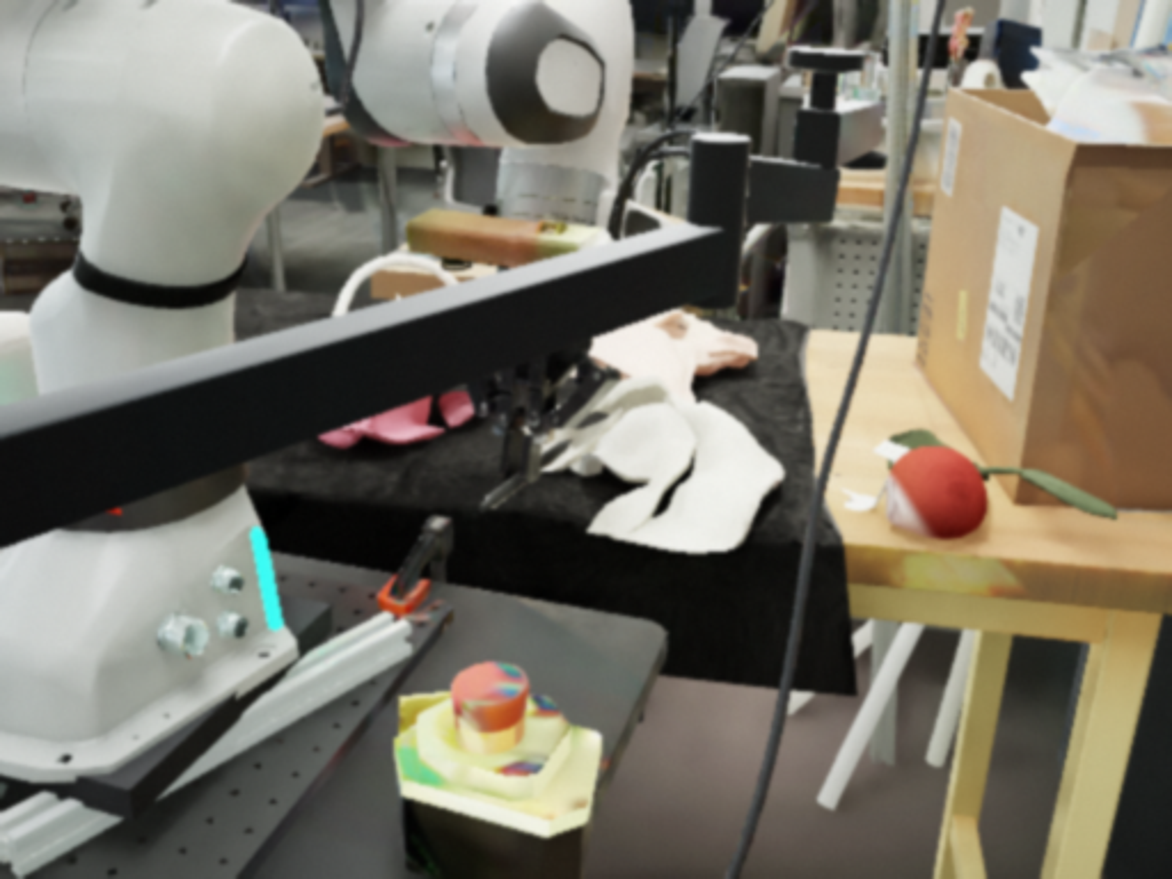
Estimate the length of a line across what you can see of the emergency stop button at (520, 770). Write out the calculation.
Physical size ≈ 10.7 cm
Edges: (396, 770), (597, 770)
Size in the image = 597 - 396 = 201 px
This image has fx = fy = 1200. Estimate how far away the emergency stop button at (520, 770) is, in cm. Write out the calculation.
Distance = focal length · physical size / size in the image = 1200 · 10.7 / 201 = 63.9 cm
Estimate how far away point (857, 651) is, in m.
2.187
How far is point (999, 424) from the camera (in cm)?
109.1
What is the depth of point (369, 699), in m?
0.781
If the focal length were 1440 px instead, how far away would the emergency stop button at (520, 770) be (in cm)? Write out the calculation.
Distance = focal length · physical size / size in the image = 1440 · 10.7 / 201 = 76.7 cm
